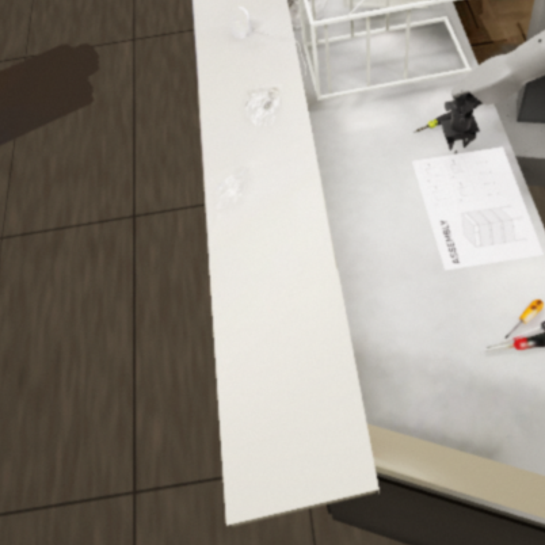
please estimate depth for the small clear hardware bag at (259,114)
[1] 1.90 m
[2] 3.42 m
[1]
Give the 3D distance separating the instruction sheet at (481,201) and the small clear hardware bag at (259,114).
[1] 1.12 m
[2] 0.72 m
[2]
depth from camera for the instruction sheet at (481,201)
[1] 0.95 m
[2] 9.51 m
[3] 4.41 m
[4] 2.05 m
[4]
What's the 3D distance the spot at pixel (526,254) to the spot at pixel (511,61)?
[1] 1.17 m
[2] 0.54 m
[2]
